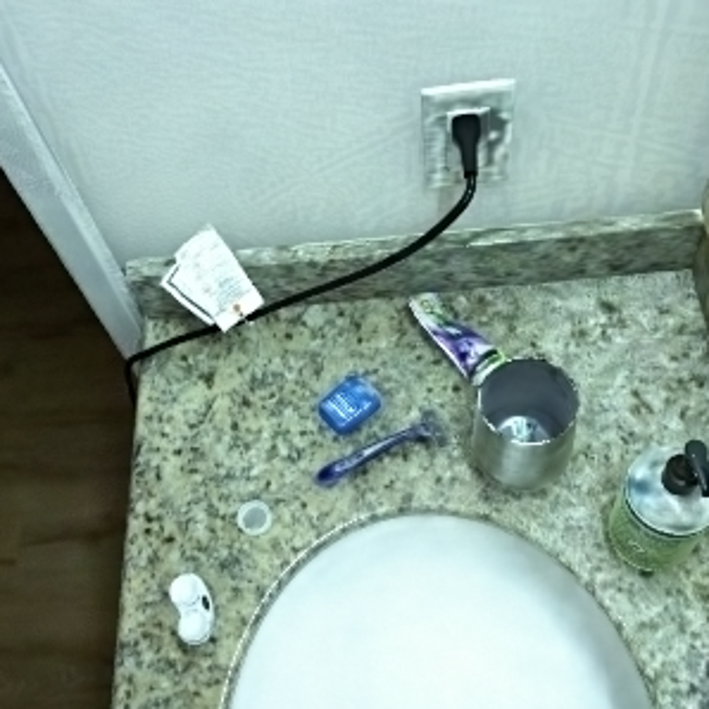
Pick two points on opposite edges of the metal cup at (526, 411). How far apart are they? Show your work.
True size ≈ 11.6 cm
Opposite edges: (515, 489), (534, 357)
Size in the image = √((534 − 515)² + (489 − 357)²) = 133 px
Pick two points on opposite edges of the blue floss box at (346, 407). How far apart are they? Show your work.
True size ≈ 5.5 cm
Opposite edges: (329, 425), (370, 384)
Size in the image = √((370 − 329)² + (425 − 384)²) = 58 px
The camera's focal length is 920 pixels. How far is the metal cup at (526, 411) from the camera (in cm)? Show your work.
Distance = focal length × true size ÷ size in the image = 920 × 11.6 ÷ 133 = 80.2 cm
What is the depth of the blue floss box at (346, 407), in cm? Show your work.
Distance = focal length × true size ÷ size in the image = 920 × 5.5 ÷ 58 = 87.2 cm
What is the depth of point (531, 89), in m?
0.71
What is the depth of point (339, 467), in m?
0.83
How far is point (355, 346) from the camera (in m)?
0.91
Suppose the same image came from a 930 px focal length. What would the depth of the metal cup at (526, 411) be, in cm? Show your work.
Distance = focal length × true size ÷ size in the image = 930 × 11.6 ÷ 133 = 81.1 cm
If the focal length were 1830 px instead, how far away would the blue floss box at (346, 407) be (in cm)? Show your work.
Distance = focal length × true size ÷ size in the image = 1830 × 5.5 ÷ 58 = 173.5 cm
